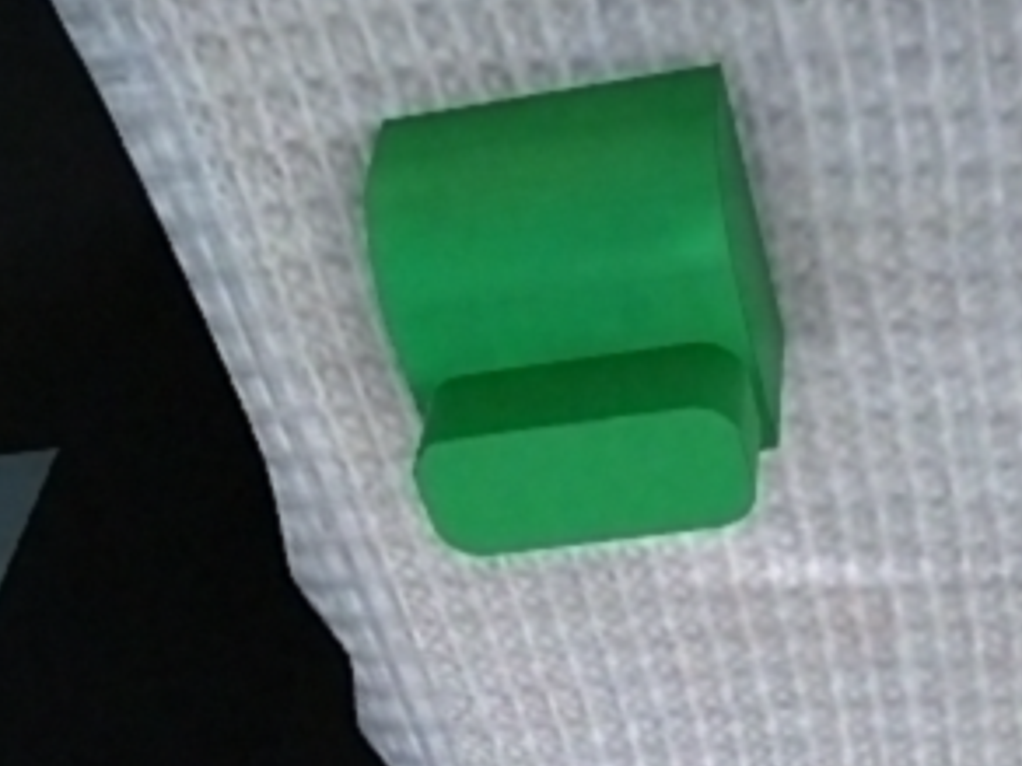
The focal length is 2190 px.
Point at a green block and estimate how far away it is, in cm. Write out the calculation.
Position in the image: (561, 372)
Edges: (543, 91), (618, 541)
Size in the image = sqrt((618 - 543)^2 + (541 - 91)^2) = 456 px
Real size: about 8.0 cm
Distance = focal length * real size / size in the image = 2190 * 8.0 / 456 = 38.4 cm
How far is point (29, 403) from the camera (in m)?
1.192
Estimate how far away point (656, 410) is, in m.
0.366
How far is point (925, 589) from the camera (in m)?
0.461
